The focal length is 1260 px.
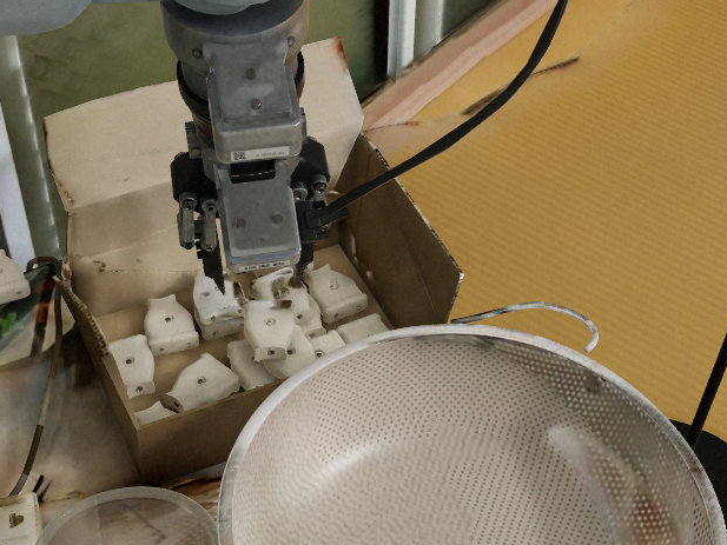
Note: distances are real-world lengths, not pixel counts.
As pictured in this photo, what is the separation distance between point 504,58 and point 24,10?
1.254 m

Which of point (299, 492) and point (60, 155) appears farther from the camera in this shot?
point (60, 155)

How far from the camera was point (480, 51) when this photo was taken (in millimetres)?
1745

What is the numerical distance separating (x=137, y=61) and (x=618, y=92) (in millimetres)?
711

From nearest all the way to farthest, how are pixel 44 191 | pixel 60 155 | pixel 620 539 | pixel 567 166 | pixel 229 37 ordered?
pixel 229 37 → pixel 620 539 → pixel 60 155 → pixel 44 191 → pixel 567 166

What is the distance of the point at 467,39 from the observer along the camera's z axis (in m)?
1.764

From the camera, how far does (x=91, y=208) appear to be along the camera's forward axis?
85.6 cm

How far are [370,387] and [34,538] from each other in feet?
0.751

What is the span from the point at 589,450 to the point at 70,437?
34.7 cm

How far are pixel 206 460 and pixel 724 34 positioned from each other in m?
1.243

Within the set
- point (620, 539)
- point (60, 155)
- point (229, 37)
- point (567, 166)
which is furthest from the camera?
point (567, 166)

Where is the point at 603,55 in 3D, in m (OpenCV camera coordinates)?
(0.334, -0.301, 1.750)

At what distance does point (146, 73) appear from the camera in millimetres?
1286

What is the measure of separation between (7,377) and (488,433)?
33.9 centimetres

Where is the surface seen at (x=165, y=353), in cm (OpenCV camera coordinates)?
(-14.2, 5.8, 89.9)

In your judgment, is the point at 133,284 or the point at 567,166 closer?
the point at 133,284

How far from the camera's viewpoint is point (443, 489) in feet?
2.682

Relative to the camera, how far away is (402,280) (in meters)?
0.904

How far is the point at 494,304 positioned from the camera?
139.3cm

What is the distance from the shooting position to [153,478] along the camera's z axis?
816 mm

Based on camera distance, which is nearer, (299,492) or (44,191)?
(299,492)

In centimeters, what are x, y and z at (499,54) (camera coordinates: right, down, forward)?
(18.7, -30.1, 174.1)

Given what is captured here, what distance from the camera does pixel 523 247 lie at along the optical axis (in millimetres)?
1462
